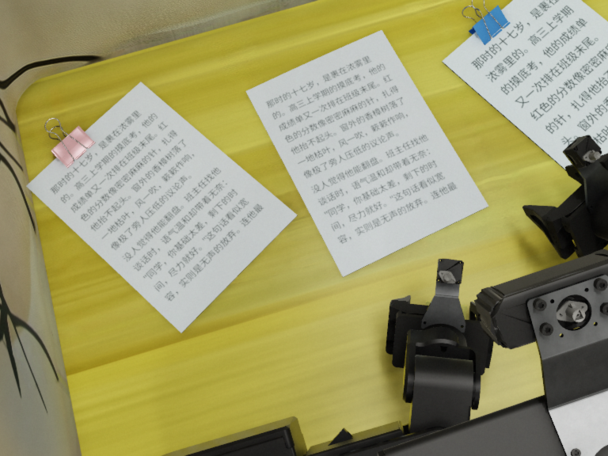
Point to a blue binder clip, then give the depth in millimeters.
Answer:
[494, 16], 1181 millimeters

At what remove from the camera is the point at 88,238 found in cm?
112.8

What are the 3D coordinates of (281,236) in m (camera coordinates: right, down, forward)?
(-0.029, 0.011, 1.110)

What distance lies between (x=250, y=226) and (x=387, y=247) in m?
0.176

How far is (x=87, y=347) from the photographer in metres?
1.078

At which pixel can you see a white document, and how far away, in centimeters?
[177, 249], 111.2 centimeters

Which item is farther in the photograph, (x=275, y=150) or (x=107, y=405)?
(x=275, y=150)

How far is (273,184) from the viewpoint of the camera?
1136 millimetres

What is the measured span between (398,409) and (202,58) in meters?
0.548

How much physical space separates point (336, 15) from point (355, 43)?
55mm

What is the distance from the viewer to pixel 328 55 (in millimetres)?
1193

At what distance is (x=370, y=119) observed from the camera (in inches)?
45.52

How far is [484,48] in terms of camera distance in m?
1.178

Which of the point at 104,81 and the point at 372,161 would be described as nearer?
the point at 372,161

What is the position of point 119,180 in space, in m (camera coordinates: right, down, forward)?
(-0.242, -0.063, 1.153)

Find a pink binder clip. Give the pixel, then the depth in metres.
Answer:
[81, 140], 1.169 metres

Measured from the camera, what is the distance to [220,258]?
1103 millimetres

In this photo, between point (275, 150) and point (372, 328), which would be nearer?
point (372, 328)

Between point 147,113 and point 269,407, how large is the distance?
43.1 cm

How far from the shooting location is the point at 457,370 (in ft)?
2.800
